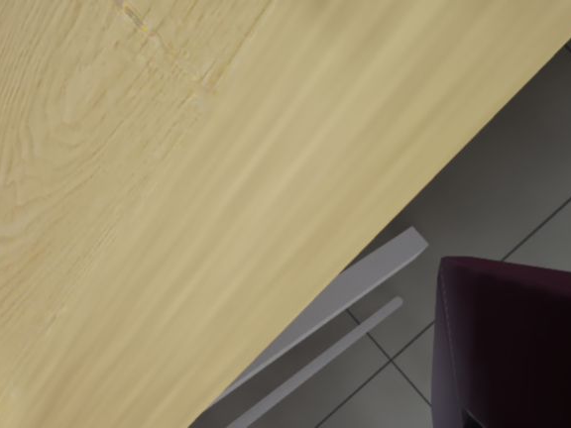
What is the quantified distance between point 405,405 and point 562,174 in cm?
52.1

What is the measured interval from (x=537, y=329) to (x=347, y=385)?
1.600 metres

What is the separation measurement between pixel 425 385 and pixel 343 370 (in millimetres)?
166

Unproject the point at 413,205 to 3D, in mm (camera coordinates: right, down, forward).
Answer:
(204, -13, 1410)

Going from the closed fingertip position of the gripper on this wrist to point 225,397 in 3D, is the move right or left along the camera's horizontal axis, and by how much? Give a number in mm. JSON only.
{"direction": "left", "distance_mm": 113}

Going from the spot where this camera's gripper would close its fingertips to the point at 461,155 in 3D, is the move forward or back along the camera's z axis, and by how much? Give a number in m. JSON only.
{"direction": "forward", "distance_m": 1.258}

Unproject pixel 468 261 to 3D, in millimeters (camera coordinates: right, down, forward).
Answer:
(13, 3, 63)

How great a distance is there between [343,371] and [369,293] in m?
0.175

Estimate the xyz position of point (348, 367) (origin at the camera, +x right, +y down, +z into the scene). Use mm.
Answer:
(113, 274, 1594)

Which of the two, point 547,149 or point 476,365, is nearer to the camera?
point 476,365

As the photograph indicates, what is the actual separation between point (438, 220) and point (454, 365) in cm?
134.8

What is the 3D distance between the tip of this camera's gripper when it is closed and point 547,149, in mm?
1239

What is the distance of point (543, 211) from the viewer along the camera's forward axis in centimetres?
128.3

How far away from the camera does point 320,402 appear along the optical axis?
5.451 ft

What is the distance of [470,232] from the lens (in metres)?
1.365

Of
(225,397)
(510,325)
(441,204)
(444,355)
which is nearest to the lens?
(510,325)

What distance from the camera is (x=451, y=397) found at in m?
0.065

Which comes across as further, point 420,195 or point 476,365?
point 420,195

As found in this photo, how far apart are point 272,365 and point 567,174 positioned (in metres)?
0.714

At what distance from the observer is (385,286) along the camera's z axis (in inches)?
58.75

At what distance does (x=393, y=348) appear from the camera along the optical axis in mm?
1522

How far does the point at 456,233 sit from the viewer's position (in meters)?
1.380

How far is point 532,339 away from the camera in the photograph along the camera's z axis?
0.142 ft

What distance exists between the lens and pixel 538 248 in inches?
51.38

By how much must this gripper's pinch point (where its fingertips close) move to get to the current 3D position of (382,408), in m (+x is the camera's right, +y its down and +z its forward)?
(0.180, 0.336, 1.502)

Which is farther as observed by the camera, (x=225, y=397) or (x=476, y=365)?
(x=225, y=397)

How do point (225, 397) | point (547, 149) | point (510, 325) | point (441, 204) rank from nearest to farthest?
point (510, 325)
point (547, 149)
point (441, 204)
point (225, 397)
